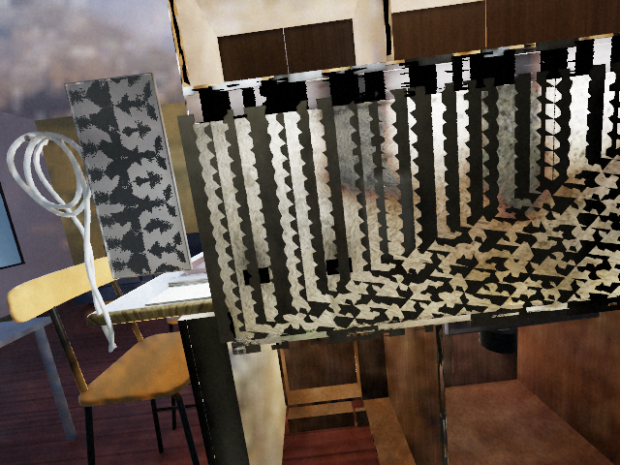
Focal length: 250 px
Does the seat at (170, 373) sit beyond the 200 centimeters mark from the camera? no
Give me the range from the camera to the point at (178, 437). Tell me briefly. Around 137.1 centimeters.
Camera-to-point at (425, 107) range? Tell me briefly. Depth: 58.9 centimeters.
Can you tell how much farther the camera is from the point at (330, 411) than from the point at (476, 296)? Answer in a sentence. Depth difference is 65.7 centimeters.
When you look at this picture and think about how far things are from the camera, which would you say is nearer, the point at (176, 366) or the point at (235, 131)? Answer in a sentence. Pretty sure it's the point at (235, 131).
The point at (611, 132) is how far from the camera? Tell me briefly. Roughly 60.2 centimeters from the viewpoint.
